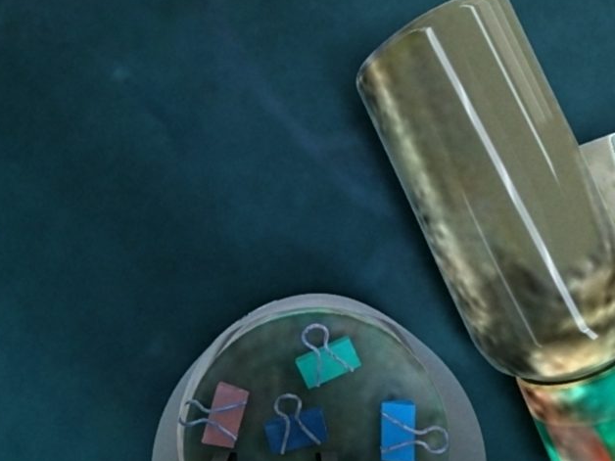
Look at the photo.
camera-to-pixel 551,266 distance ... 0.154 m.
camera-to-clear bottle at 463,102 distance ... 0.156 m.
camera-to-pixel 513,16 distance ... 0.165 m.
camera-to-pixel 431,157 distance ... 0.164 m.
